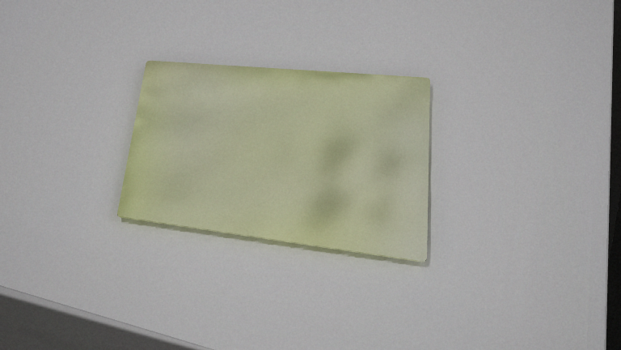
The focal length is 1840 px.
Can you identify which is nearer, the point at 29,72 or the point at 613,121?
the point at 29,72

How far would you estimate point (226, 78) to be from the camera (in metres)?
0.462

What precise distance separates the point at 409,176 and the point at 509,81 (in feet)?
0.159

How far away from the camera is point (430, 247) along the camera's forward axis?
1.381 ft

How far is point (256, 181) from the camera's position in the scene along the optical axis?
433mm

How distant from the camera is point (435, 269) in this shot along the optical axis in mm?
415

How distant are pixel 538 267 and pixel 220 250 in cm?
7.3

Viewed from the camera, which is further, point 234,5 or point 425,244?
point 234,5

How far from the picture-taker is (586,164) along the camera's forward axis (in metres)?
0.444

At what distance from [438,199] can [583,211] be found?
0.034 meters

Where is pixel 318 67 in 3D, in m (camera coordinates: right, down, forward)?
(0.002, -0.027, 0.470)

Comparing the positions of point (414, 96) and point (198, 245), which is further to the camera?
point (414, 96)

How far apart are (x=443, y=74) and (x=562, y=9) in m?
0.044

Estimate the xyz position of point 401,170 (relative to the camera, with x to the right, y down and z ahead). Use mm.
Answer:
(22, -1, 437)

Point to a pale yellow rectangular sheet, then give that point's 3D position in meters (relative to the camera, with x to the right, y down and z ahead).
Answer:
[311, 188], at (0.000, 0.003, 0.431)

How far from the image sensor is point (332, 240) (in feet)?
1.372

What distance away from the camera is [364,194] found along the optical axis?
0.430m

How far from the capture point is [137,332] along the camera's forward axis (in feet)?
1.216
